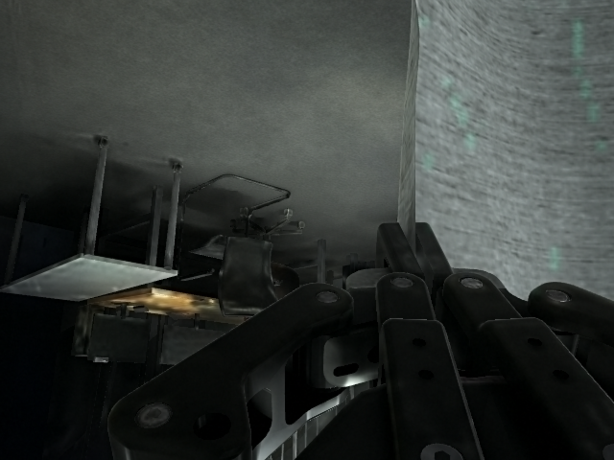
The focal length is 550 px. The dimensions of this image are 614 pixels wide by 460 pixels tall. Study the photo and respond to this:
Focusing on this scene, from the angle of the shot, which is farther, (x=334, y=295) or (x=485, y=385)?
(x=334, y=295)

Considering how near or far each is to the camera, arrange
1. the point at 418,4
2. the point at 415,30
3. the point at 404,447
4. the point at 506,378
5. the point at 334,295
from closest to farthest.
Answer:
the point at 404,447
the point at 506,378
the point at 334,295
the point at 415,30
the point at 418,4

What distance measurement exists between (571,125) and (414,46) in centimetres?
11.8

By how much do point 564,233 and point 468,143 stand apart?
6.1cm

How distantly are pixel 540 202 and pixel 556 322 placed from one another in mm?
132

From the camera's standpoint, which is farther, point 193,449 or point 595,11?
point 595,11

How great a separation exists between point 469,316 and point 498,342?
0.048 ft

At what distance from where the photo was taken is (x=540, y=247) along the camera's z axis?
23.1cm

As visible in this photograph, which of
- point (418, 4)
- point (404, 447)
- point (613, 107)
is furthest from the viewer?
point (613, 107)

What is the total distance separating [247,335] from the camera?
0.110m

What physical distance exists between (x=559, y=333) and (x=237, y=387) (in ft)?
0.236

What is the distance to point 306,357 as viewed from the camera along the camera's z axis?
12.5 centimetres

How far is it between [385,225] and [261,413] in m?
0.074

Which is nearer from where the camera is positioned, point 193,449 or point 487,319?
point 193,449

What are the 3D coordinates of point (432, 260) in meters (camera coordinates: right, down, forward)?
(0.033, 0.008, 0.144)

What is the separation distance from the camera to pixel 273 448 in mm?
115

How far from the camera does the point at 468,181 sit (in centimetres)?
21.5

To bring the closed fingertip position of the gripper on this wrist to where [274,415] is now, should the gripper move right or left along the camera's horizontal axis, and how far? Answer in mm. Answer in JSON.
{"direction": "left", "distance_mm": 36}

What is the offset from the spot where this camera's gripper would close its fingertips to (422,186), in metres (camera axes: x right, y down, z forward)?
(0.012, -0.023, 0.025)

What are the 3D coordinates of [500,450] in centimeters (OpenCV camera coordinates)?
(3.0, 3.4, 8.5)

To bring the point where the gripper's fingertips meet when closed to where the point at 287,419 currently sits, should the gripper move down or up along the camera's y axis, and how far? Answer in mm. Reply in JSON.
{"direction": "down", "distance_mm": 34}

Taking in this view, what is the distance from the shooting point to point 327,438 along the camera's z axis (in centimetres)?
8.8

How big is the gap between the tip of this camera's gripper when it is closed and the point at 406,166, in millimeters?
28

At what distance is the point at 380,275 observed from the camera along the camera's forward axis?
0.471ft

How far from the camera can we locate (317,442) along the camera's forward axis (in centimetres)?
8.8

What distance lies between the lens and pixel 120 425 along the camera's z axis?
8.7 cm

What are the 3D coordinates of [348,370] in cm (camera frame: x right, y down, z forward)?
(0.9, 3.2, 12.5)
